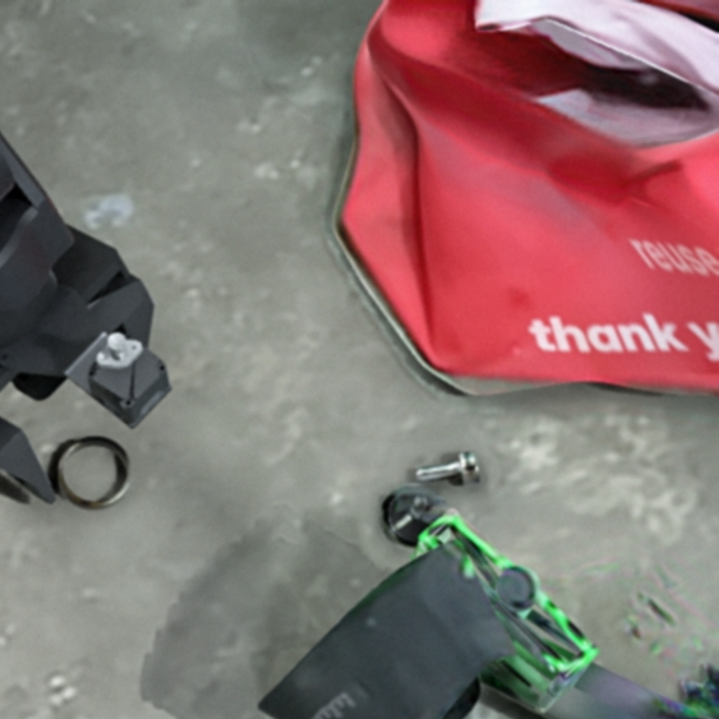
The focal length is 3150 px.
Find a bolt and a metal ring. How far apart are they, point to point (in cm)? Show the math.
Bolt: at (470, 458), depth ≈ 145.3 cm
Metal ring: at (101, 440), depth ≈ 146.1 cm
Gap in the image plane ≈ 17.1 cm
Depth gap = 146.1 - 145.3 = 0.8 cm
Straight-line distance = √(gap in the image plane² + depth gap²) = √(17.1² + 0.8²) = 17.1 cm
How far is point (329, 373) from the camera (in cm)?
148.4
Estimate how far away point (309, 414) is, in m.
1.48
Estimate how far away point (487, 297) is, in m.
1.46
